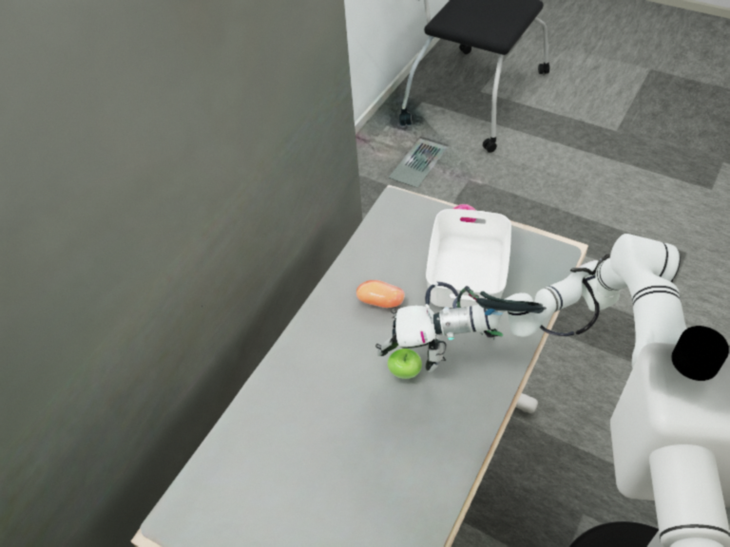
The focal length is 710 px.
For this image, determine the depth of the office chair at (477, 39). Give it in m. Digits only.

3.18

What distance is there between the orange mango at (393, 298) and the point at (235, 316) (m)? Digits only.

0.46

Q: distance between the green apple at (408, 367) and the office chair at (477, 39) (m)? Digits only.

2.03

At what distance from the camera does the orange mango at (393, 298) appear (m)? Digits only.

1.81

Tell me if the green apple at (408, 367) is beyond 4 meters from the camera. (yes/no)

No.

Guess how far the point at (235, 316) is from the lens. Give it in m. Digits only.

1.97

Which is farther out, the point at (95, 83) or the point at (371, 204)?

point at (371, 204)

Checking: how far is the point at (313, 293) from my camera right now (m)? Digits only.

1.90

